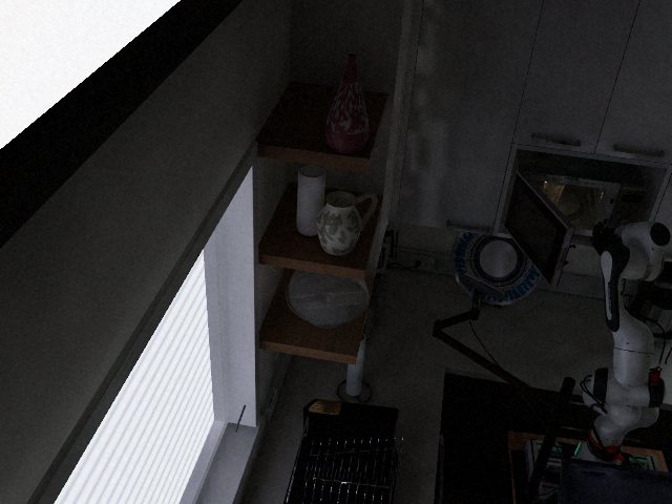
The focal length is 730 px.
Q: What's the straight distance from the dark red vase at (353, 127) over to the dish drying rack at (326, 478)? Say it as you would aloud.
A: One hundred twenty-three centimetres
Q: What's the straight distance from the cabinet door at (592, 30) over to point (126, 160)? Say it as you would aloud.
A: One hundred eighty-three centimetres
Q: What's the straight distance from point (433, 173) over to the leaf patterned jug at (344, 228)? Say it as you would aloud.
A: Eighty-seven centimetres
Q: What's the straight distance from point (537, 323) over to point (328, 185)? Say it as you would aloud.
A: One hundred thirty-seven centimetres
